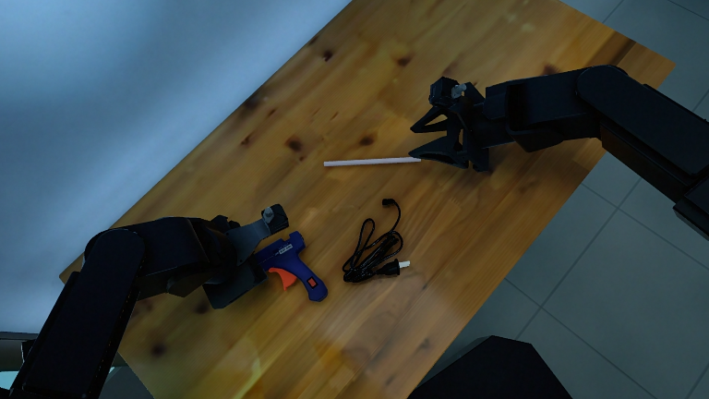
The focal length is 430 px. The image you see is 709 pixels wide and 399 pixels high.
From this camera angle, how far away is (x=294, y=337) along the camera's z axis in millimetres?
591

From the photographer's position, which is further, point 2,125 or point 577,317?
point 577,317

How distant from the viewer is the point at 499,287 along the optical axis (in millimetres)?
1279

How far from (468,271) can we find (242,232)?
311 mm

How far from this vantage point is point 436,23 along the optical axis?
74.5cm

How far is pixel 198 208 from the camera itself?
0.672 meters

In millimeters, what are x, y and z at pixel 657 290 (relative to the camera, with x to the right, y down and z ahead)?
(872, 261, 1232)

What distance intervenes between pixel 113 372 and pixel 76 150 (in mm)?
678

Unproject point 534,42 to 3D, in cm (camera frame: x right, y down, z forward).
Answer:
(30.0, -26.0, 71.2)

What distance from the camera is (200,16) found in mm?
560

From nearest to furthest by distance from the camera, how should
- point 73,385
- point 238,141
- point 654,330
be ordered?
point 73,385
point 238,141
point 654,330

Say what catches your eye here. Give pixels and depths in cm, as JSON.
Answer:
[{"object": "white glue stick", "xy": [381, 161], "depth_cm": 66.0}, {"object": "blue glue gun", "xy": [285, 257], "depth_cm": 60.7}, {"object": "black power cord", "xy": [386, 269], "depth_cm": 58.4}]

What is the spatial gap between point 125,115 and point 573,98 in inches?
21.66

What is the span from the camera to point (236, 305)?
2.017 ft

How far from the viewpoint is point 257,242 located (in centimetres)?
51.9

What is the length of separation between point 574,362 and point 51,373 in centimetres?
125.5

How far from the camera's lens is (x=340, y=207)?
25.55 inches

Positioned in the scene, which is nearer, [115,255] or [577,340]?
[115,255]
